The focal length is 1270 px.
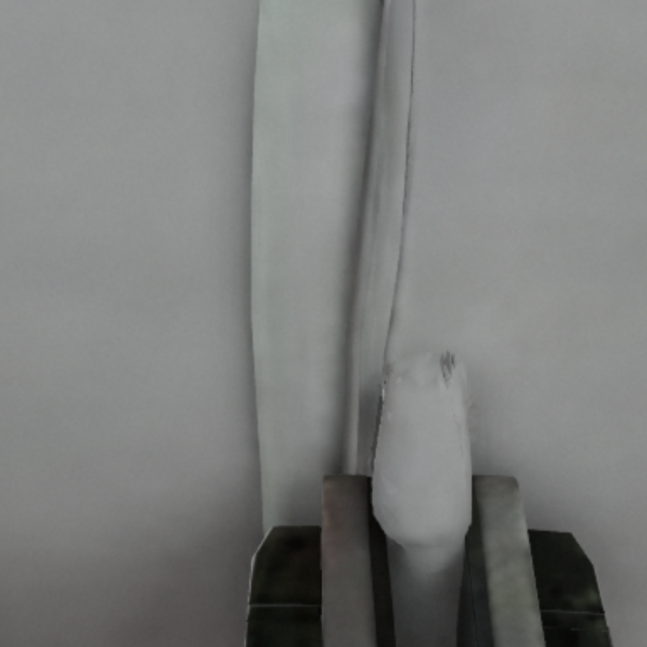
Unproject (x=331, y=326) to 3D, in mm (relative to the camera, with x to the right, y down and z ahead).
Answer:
(1, 0, 130)

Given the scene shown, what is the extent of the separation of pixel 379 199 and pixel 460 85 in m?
0.01

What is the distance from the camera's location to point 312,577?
0.13m

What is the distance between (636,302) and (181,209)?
0.05 metres

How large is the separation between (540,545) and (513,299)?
25 mm

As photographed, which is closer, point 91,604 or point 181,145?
point 181,145

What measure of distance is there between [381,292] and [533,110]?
0.076ft

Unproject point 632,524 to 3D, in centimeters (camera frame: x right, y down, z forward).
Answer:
(3.4, 2.2, 14.0)

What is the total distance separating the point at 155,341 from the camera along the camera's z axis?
5.34 inches

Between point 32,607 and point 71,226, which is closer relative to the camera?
point 71,226

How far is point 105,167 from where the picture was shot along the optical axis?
0.13 m

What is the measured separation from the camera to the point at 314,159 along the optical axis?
12.2 cm

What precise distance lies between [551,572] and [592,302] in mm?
27

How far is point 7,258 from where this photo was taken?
131mm

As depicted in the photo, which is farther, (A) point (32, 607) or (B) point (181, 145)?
(A) point (32, 607)

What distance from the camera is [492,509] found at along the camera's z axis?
129mm

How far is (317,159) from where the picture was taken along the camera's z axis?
122 millimetres

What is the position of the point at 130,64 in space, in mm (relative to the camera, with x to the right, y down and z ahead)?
(-18, -25, 121)

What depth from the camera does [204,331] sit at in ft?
0.44

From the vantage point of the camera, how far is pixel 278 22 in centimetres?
11.7
